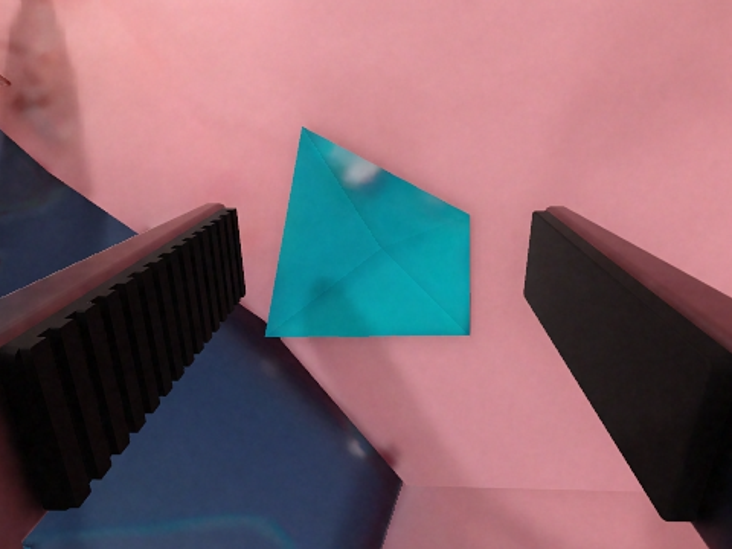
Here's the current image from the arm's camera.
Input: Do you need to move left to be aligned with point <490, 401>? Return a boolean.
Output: false
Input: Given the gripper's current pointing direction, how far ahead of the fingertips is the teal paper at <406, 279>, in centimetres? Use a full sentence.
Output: The along-axis distance from the fingertips to the teal paper at <406, 279> works out to 1.8 centimetres.
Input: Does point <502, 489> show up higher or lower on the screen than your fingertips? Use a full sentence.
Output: In the 2D image, point <502, 489> appears lower than the fingertips.
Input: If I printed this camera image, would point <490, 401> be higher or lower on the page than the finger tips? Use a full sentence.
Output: In the camera image, point <490, 401> appears lower than the finger tips.
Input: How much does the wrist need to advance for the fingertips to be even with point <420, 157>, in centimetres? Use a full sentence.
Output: The gripper's remaining advance to be level with point <420, 157> is 4.0 centimetres.
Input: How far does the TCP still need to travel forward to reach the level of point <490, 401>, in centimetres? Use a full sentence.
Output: The approach depth from the fingertips to point <490, 401> is about 0.7 centimetres.
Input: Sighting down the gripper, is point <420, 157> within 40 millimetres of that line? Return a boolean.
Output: true
